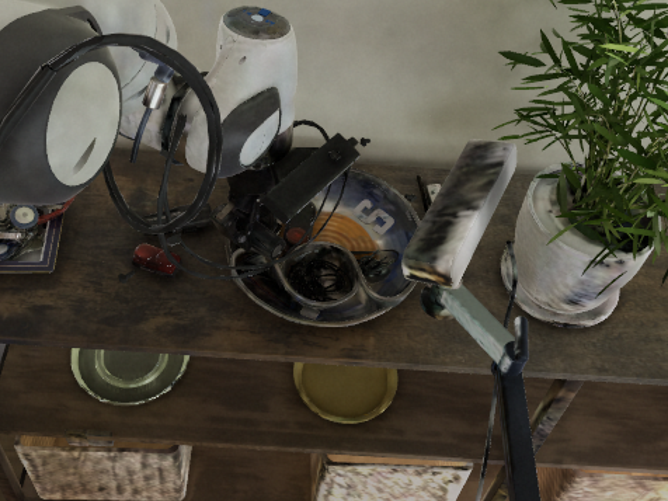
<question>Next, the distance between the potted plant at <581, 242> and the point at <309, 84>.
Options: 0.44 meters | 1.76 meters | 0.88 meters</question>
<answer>0.44 meters</answer>
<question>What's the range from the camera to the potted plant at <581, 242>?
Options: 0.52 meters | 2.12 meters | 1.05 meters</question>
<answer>1.05 meters</answer>
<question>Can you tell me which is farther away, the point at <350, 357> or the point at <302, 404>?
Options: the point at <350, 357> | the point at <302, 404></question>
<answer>the point at <302, 404></answer>
